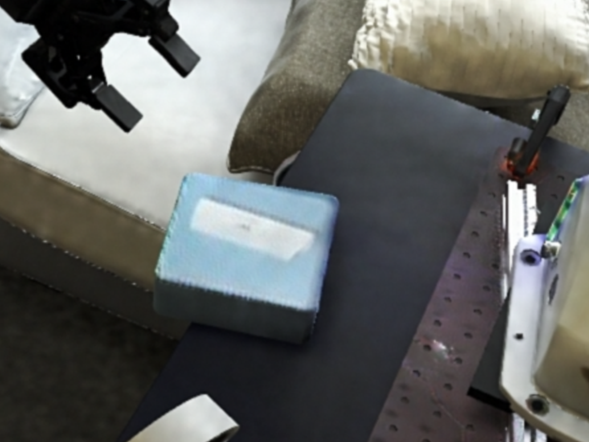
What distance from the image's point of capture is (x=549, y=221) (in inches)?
32.81

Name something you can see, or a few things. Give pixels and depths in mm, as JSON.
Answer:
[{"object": "black orange clamp", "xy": [516, 158], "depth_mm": 906}, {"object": "light blue box", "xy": [271, 248], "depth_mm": 779}]

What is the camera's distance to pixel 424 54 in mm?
1134

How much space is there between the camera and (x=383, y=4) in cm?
116.7

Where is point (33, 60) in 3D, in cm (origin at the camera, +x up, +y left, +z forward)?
(12.8, 20.7, 84.2)

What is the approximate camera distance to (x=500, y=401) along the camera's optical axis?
0.716 metres

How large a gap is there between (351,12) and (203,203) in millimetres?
606

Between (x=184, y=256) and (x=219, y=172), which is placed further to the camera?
(x=219, y=172)

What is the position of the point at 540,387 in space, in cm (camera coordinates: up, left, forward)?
(-11.3, -16.8, 71.4)

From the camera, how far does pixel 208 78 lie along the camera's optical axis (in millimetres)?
1465

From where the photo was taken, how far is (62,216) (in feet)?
4.579

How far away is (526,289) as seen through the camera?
0.777 m

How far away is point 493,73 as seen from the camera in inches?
44.72

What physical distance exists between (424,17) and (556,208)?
366mm

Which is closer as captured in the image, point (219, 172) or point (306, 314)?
point (306, 314)

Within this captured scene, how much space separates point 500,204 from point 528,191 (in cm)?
2.7

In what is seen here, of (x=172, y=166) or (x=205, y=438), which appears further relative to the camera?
(x=172, y=166)

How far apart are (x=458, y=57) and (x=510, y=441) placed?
1.754 feet
